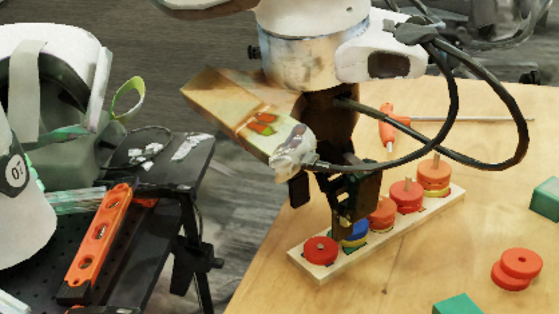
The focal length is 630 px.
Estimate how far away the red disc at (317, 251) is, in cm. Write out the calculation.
Actual span ≈ 3.5 cm
Edges: (303, 251), (338, 251)
Span in the image = 338 - 303 = 35 px
Depth = focal length · actual span / span in the image = 630 · 3.5 / 35 = 63.0 cm
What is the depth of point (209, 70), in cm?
53.1
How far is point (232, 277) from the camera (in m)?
1.86
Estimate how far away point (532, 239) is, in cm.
65.2
